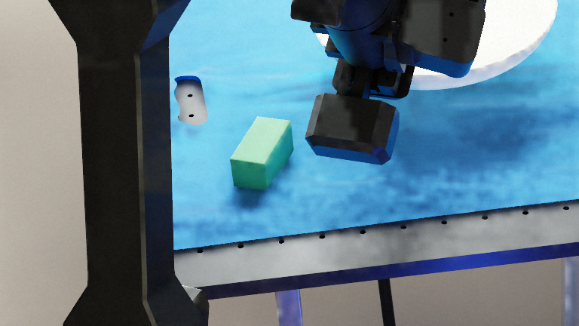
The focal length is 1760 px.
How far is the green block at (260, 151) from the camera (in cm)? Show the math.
Actual size ≈ 4.0 cm
Edge pixels: (242, 140), (283, 167)
Size in the image = √((283 − 242)² + (167 − 140)²) = 49 px
Depth = focal length × actual size / size in the image = 1760 × 4.0 / 49 = 143.7 cm
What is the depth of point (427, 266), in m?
1.256
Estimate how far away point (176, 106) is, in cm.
143.0
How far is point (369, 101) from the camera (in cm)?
126.1
